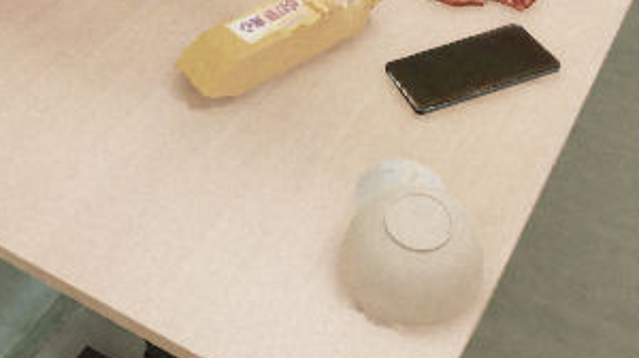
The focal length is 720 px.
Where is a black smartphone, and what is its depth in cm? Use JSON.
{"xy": [510, 52], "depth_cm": 73.9}
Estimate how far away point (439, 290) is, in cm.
52.5
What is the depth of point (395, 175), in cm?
63.9
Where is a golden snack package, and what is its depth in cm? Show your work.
Pixel: (282, 35)
Edge pixels: (265, 2), (295, 63)
Size in the image = √((295 − 265)² + (63 − 2)²) = 68 px
Real size ≈ 7.0 cm
Depth = focal length × real size ÷ size in the image = 720 × 7.0 ÷ 68 = 74.1 cm
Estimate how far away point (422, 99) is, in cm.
69.5
